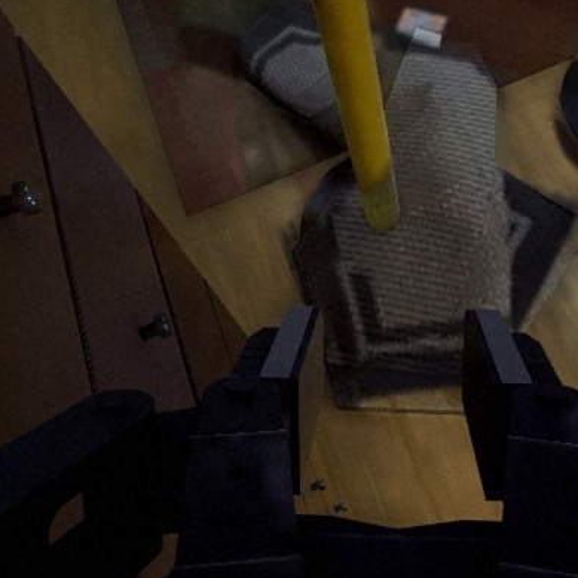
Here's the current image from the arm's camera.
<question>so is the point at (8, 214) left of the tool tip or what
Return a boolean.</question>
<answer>True</answer>
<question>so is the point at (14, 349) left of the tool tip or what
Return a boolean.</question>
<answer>True</answer>
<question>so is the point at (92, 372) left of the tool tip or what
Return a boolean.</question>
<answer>True</answer>
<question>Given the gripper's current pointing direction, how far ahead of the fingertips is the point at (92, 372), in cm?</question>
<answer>Something like 16.0 cm.</answer>
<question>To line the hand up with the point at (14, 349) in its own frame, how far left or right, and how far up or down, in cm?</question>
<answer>It's 13.4 cm left and 4.4 cm down in the gripper's frame.</answer>
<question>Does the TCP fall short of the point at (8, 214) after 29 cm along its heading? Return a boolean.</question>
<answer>False</answer>
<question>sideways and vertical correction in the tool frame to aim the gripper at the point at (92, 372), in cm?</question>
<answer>Go 13.3 cm left and 8.2 cm down.</answer>
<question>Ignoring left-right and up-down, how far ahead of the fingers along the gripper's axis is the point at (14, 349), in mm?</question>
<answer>98 mm from the fingertips.</answer>
